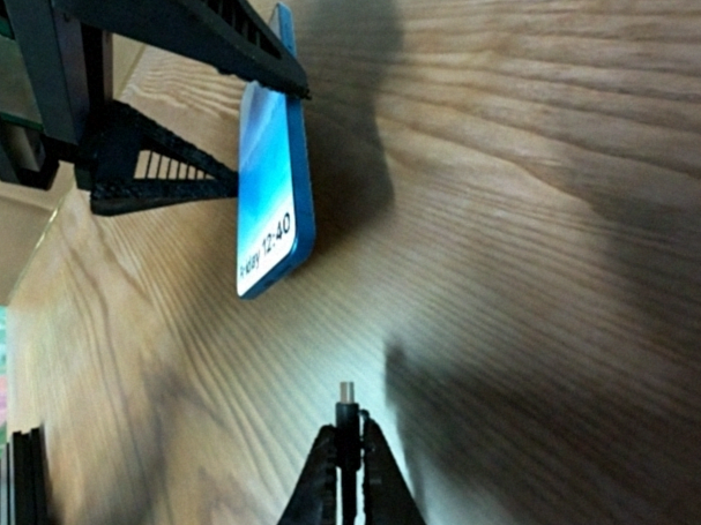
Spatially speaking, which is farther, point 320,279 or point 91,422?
point 91,422

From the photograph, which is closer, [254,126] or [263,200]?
[263,200]

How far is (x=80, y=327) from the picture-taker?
0.936 feet

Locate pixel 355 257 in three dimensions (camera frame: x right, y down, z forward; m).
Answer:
(0.002, -0.002, 0.140)

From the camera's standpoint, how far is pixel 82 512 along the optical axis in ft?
0.645

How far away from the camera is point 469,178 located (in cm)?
12.2

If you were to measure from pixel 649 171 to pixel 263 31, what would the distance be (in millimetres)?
154

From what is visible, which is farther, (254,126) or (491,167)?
(254,126)

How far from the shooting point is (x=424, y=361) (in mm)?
111

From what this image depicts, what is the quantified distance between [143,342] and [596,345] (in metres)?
0.293

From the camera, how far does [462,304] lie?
11.0 centimetres

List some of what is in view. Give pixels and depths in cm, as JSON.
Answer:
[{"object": "blue phone", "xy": [277, 190], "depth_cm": 10.9}, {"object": "cable plug", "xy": [345, 419], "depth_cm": 8.7}]

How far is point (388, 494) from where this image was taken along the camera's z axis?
0.057 m

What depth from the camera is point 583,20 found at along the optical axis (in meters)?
0.116

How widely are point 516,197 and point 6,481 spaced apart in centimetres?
47.4

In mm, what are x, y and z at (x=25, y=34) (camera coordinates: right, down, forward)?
(-84, -59, 64)

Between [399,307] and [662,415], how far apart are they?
85 millimetres

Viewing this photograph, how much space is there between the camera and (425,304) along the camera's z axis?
117mm
